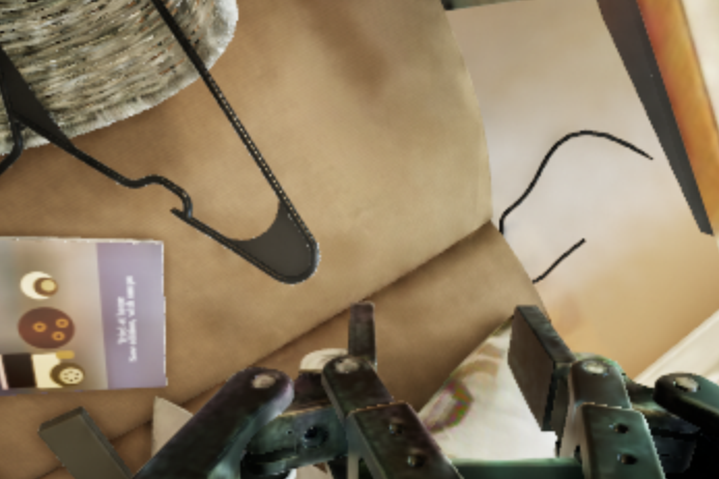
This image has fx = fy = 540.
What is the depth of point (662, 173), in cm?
132.1
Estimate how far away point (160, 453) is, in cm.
9.5
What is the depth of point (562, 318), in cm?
137.4
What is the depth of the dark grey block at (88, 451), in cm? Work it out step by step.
True size ≈ 4.8 cm
Opposite edges: (66, 470), (106, 437)
Size in the image = √((106 − 66)² + (470 − 437)²) = 52 px
Depth = focal length × true size ÷ size in the image = 540 × 4.8 ÷ 52 = 49.8 cm
